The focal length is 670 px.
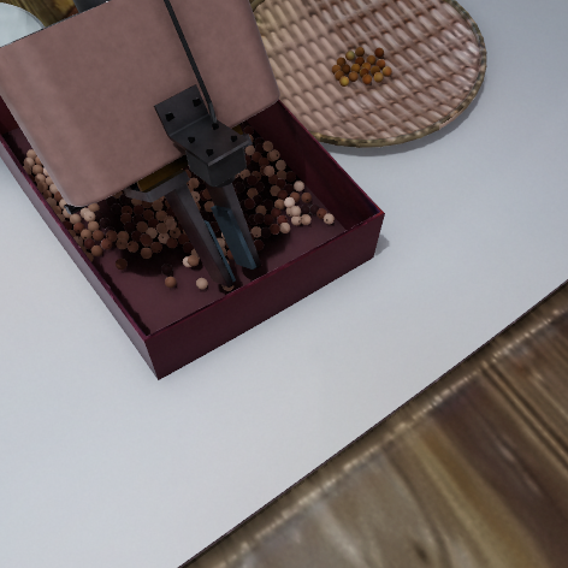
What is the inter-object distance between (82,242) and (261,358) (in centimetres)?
15.1

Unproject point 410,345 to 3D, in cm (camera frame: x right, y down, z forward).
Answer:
(8.5, 4.2, 44.7)

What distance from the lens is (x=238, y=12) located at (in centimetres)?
38.2

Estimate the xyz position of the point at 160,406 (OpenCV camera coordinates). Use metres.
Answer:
(-0.076, 0.076, 0.414)

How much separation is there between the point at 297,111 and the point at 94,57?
23.6 cm

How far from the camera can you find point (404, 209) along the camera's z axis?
51.2 cm

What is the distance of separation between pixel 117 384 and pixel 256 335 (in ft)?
0.311

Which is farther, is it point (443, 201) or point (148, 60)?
point (443, 201)

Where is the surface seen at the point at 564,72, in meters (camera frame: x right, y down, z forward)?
(0.244, -0.182, 0.590)

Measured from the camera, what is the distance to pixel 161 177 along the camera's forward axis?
1.246ft

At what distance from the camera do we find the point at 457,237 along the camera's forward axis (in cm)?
49.9

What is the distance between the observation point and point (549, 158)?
0.540m

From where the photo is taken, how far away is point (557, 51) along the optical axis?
60.5 cm

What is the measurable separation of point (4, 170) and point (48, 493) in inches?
10.09

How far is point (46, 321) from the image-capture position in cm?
44.3

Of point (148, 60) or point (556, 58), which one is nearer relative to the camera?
point (148, 60)

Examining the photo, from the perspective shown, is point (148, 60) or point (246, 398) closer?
point (148, 60)

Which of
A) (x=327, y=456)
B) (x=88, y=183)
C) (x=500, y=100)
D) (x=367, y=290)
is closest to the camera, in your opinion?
(x=88, y=183)

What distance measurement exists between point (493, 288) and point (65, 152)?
11.70 inches

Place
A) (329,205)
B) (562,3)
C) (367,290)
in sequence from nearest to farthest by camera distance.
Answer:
(367,290)
(329,205)
(562,3)

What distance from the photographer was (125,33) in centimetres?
34.9

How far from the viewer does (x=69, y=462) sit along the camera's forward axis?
0.390 m

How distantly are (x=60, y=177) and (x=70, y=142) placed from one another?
21mm
